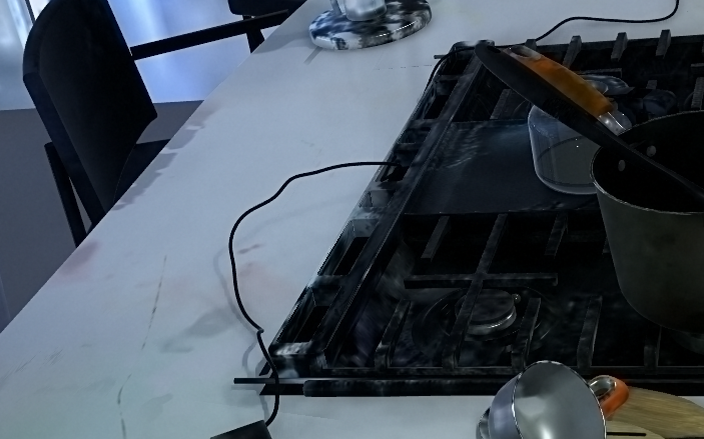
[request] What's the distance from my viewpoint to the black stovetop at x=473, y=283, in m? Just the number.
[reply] 1.30
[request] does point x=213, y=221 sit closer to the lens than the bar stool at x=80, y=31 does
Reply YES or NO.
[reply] YES
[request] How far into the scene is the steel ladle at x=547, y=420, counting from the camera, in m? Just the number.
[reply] 0.82
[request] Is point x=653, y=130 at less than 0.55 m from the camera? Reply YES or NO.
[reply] NO
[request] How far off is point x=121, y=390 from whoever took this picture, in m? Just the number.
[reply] 1.32
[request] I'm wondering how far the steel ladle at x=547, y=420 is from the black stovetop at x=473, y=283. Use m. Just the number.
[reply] 0.49
